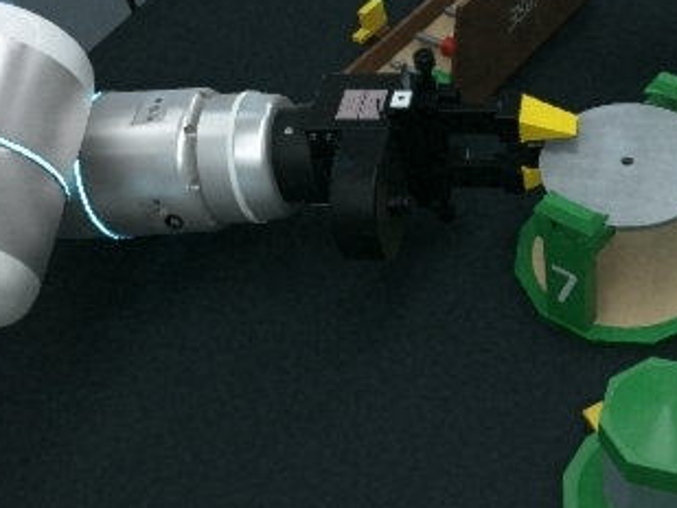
For this image, determine the depth of the round green container @ (623, 312). I need it in meters. Just the number. 0.572
For this image, determine the depth of point (60, 99). I need it in meters. Just the number. 0.534
For this image, determine the depth of point (643, 410). I need it in meters. Just the number. 0.418
For this image, determine the depth of point (419, 90). I need it in meters. Just the number. 0.567
